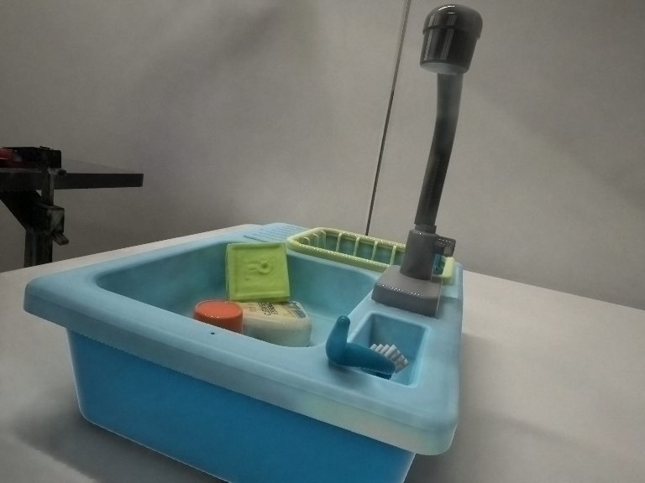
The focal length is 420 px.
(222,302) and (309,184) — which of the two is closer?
(222,302)

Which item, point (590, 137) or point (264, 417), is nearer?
point (264, 417)

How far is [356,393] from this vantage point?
19.4 cm

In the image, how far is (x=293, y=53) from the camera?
1.021 meters

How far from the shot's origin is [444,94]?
28.8 centimetres

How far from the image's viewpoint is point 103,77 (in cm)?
121.3

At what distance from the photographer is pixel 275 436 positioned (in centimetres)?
22.4

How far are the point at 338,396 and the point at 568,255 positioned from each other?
869 millimetres

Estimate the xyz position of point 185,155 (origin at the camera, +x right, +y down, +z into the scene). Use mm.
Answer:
(-382, -239, 1163)

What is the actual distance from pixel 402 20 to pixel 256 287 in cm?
80.6

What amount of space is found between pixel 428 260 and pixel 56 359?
32.5 cm

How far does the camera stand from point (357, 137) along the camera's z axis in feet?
3.283

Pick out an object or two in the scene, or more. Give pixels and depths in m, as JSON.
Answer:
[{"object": "blue dish brush", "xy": [383, 366], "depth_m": 0.227}, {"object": "yellow green dish rack", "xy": [314, 250], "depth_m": 0.438}, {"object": "green block", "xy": [251, 277], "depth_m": 0.377}, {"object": "grey toy faucet", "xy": [442, 58], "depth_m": 0.227}]

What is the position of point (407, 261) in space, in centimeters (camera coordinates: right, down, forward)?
(7.3, 1.7, 35.9)

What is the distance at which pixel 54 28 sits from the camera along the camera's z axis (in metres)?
1.245

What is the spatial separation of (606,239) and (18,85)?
66.44 inches

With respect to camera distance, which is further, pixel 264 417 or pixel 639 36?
pixel 639 36

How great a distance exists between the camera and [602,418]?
0.400 m
